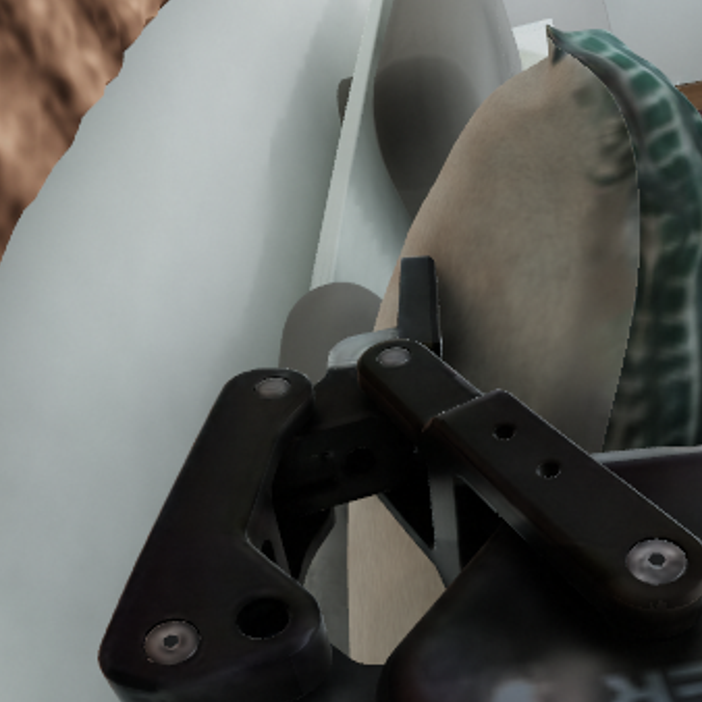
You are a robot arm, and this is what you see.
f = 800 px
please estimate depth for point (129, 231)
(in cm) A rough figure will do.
~65 centimeters.
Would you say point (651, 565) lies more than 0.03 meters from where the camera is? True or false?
True.
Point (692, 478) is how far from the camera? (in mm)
~91 millimeters.
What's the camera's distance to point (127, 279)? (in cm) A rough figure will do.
~64 centimeters.
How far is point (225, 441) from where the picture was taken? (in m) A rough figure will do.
~0.11 meters.
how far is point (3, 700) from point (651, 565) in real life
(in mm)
~480 millimeters.
